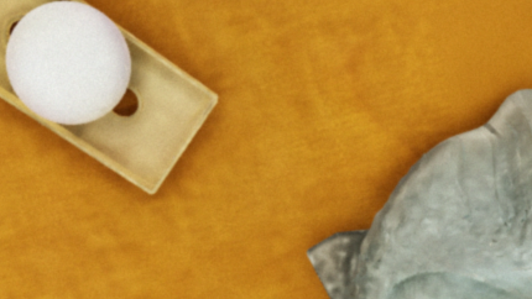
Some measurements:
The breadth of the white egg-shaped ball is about 1.4 inches.
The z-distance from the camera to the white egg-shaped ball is 8.9 inches.
